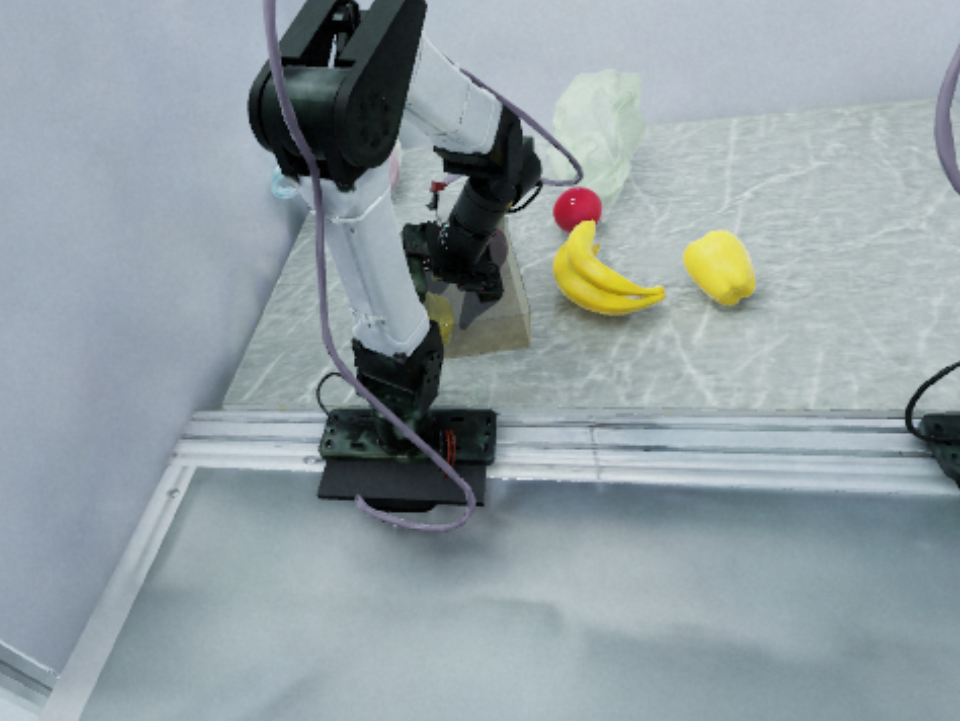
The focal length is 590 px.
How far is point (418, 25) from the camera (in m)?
0.417
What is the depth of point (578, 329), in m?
0.779
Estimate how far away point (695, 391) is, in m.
0.674
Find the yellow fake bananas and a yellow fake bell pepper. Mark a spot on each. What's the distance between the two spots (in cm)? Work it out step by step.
Yellow fake bananas: at (586, 284), depth ~ 75.9 cm
Yellow fake bell pepper: at (724, 284), depth ~ 72.7 cm
Difference across the image ~ 15.8 cm
Depth difference = 75.9 - 72.7 = 3.2 cm
Straight-line distance = sqrt(difference across the image**2 + depth difference**2) = sqrt(15.8**2 + 3.2**2) = 16.1 cm
